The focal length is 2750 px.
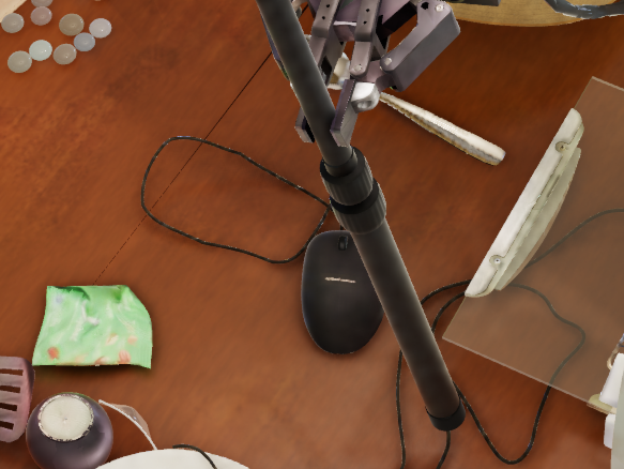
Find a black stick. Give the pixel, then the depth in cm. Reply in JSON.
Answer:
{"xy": [360, 201], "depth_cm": 175.9}

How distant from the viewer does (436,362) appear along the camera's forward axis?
194.1cm

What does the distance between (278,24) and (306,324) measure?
1.836 ft

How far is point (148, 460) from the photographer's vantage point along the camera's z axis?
2046mm

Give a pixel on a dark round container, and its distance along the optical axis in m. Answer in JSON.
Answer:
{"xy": [77, 430], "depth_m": 2.032}

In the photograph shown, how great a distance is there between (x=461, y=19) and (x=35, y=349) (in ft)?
1.417

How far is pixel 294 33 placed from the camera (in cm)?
161.9

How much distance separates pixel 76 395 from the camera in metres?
2.046

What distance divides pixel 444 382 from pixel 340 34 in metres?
0.335

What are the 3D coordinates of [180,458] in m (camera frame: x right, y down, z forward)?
(-0.098, 0.167, 2.045)

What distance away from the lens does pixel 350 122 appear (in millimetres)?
1707

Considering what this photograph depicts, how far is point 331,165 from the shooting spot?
5.682 feet

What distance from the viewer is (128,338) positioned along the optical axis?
6.989 feet

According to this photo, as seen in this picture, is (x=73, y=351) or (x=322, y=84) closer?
(x=322, y=84)

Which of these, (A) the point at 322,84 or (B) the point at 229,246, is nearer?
(A) the point at 322,84

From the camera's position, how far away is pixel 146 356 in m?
2.123

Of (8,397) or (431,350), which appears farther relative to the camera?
(8,397)

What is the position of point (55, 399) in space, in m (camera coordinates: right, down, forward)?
(-0.192, 0.123, 2.046)

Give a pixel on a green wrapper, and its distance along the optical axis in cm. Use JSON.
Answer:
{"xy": [105, 336], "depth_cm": 213.0}

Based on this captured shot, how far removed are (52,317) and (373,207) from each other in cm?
45.7
